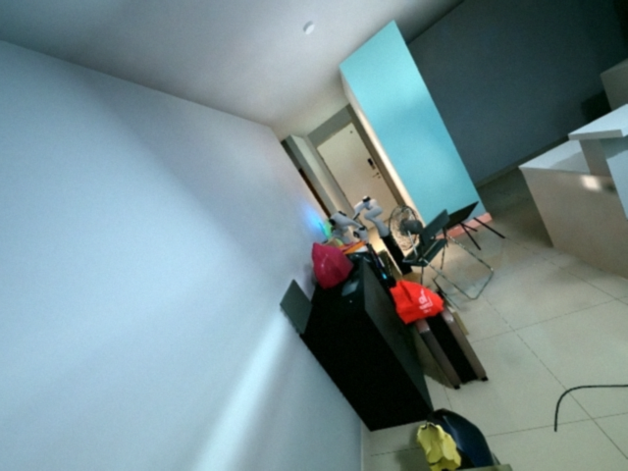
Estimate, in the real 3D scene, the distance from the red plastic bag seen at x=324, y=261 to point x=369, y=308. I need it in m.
0.5
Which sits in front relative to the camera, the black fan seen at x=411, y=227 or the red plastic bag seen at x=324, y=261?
red plastic bag
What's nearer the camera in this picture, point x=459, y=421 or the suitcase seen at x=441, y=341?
point x=459, y=421
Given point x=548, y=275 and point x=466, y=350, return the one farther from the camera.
point x=548, y=275
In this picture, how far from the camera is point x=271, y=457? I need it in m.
0.9
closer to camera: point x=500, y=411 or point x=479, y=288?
point x=500, y=411
